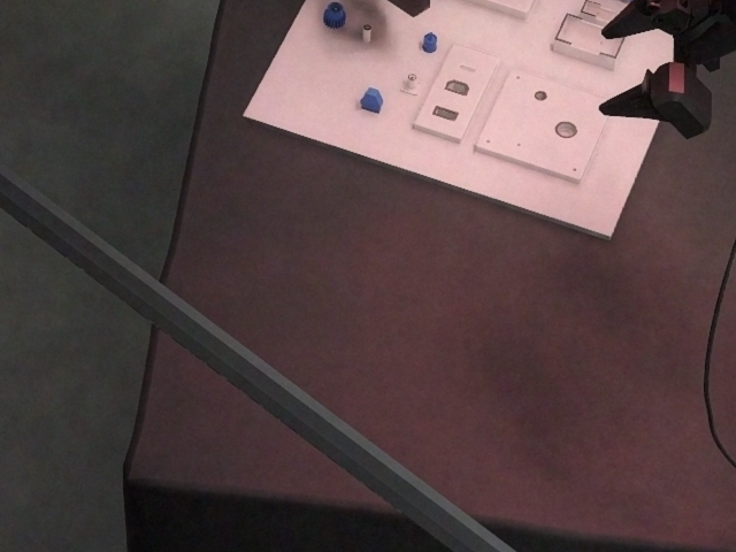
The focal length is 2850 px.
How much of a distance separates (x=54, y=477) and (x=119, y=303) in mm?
270

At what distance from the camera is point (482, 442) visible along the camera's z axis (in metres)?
2.605

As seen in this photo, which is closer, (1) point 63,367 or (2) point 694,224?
(2) point 694,224

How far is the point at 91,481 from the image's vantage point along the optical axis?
3440 millimetres

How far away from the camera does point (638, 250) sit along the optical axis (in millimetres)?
2748

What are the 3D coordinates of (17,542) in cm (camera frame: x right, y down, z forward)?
(-41.2, 31.4, 338.5)

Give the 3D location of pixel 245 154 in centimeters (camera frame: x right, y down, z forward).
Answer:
(-11.9, -11.9, 279.0)

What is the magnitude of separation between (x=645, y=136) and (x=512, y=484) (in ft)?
1.433

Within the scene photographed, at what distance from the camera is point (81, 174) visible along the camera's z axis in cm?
372.2

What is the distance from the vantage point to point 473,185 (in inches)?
109.32

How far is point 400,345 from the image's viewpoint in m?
2.666

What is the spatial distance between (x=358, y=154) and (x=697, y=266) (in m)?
0.350

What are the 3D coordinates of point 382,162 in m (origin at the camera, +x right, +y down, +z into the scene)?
(0.014, -0.111, 2.790)

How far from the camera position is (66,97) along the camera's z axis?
3799 mm

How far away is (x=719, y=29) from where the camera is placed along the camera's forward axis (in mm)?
2427

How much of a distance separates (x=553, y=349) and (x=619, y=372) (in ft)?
0.215

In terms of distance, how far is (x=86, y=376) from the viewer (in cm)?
353.1

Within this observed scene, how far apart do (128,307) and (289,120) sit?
0.837 metres

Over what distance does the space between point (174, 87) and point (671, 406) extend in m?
1.350
